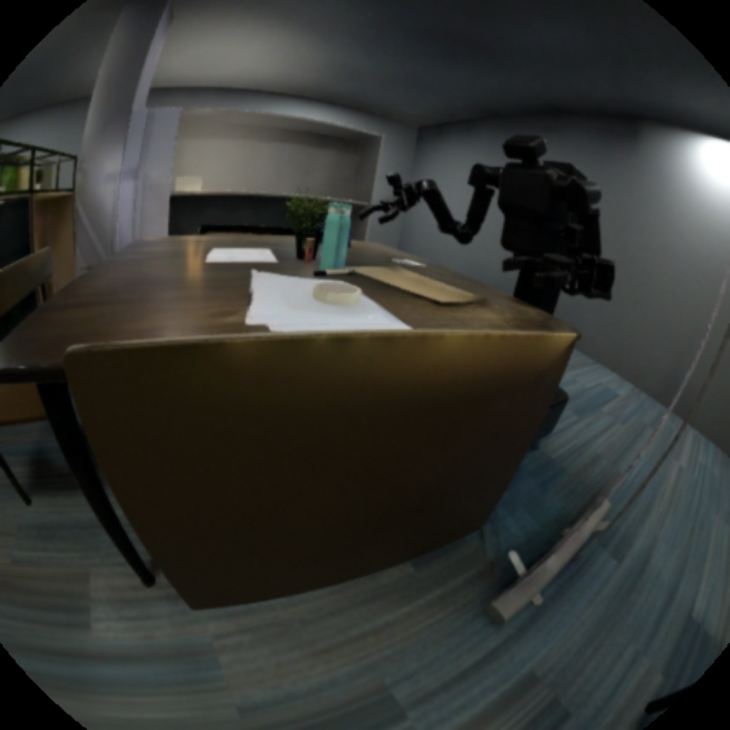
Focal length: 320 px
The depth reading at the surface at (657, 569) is 73.0 centimeters.
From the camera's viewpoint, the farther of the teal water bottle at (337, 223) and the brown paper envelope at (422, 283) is the brown paper envelope.
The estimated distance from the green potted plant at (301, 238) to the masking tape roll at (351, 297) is 49.5 centimeters.
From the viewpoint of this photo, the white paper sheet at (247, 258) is 90.4 centimeters away.
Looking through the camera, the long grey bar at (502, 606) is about 66.4 centimeters away.
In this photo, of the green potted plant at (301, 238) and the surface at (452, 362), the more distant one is the green potted plant at (301, 238).
